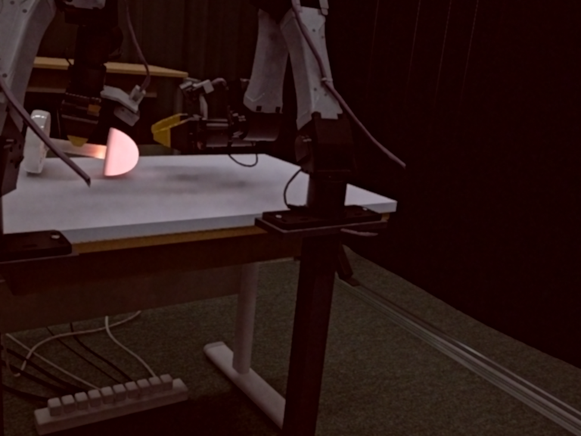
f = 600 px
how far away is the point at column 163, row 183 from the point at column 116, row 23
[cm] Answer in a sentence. I get 29.8 cm.
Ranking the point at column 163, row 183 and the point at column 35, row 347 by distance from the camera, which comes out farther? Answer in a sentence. It's the point at column 35, row 347.
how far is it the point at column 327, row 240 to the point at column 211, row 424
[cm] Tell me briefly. About 73.2 cm, straight-line.
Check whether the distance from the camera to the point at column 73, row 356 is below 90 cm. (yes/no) no
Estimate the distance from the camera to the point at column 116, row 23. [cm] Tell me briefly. Somewhere near 103.9 cm.
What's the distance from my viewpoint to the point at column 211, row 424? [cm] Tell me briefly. Approximately 144.8 cm.
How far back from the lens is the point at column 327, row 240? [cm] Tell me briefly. Estimated at 94.3 cm.
